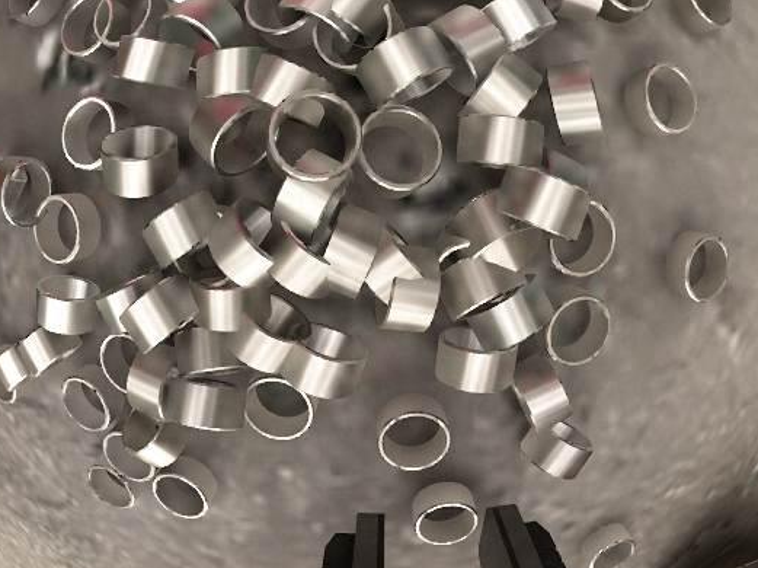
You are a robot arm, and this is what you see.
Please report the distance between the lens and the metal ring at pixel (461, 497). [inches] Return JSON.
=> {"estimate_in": 3.9}
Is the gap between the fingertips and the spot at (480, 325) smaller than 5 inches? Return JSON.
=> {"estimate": true}
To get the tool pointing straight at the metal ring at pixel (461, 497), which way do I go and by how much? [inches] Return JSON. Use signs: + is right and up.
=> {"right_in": 0.3, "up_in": 0.3}
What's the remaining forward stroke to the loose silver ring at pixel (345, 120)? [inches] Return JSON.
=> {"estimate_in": 0.4}
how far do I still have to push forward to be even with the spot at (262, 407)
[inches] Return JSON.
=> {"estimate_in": 0.8}
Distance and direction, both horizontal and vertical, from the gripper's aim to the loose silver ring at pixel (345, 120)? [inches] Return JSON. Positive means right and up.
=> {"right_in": -0.8, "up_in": 3.9}
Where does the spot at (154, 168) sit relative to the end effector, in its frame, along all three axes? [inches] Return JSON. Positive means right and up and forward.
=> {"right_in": -2.3, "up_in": 3.6, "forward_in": 0.2}
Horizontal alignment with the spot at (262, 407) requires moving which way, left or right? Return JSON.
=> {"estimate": "left"}
